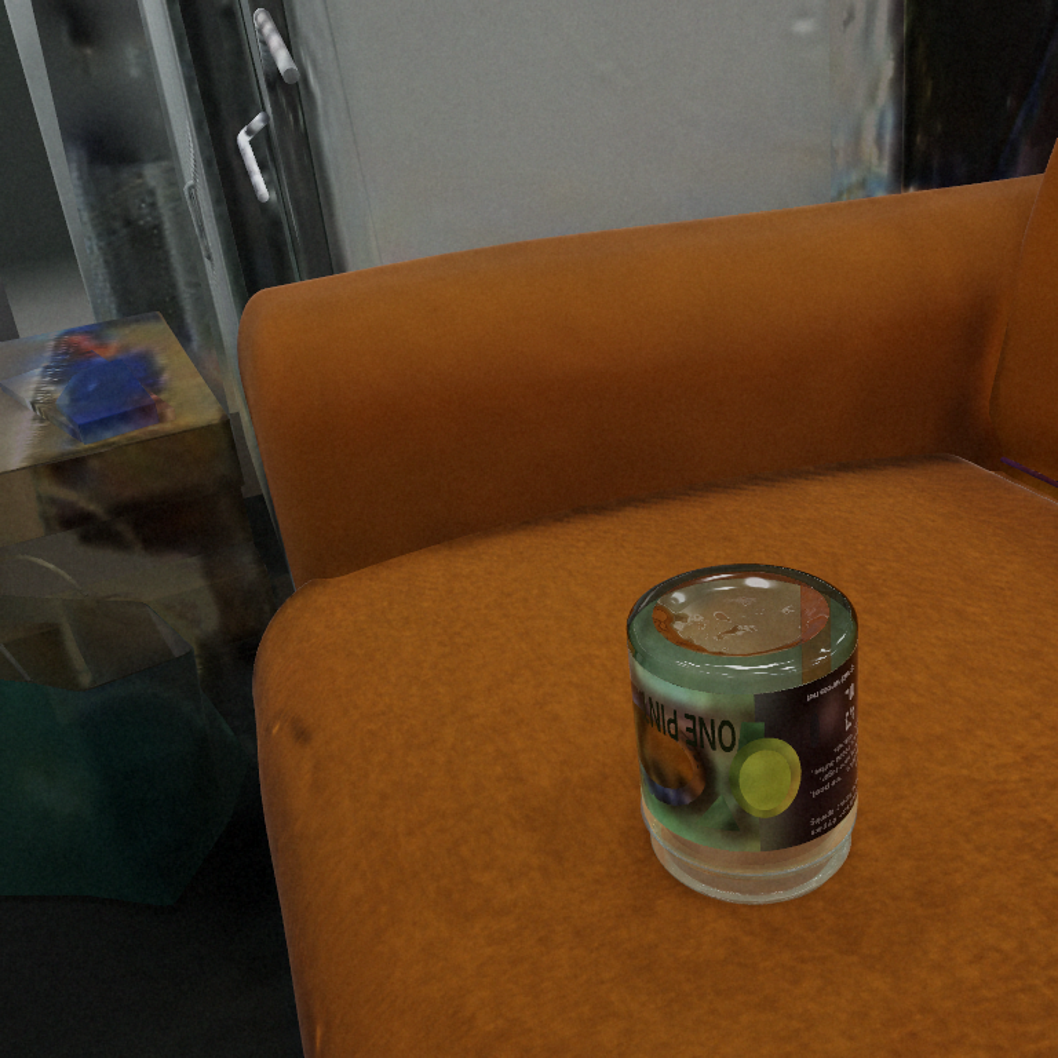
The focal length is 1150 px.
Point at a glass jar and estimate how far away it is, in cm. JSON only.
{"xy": [747, 723], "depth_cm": 39.3}
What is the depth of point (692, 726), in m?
0.401
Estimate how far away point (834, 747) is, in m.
0.408
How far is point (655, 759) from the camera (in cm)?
42.4
